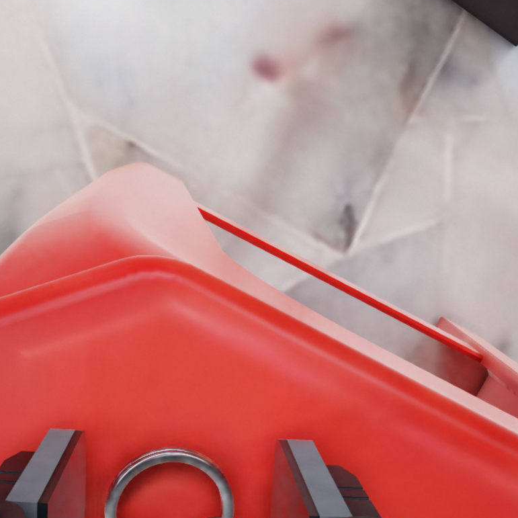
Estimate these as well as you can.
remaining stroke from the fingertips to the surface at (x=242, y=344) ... 1.9 cm.
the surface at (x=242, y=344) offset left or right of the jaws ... 1.4 cm right.
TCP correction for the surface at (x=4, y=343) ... 3.8 cm left; 2.5 cm up.
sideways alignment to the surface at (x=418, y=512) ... 5.2 cm right.
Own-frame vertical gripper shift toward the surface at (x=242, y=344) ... Up.
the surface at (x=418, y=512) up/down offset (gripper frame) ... 1.1 cm down.
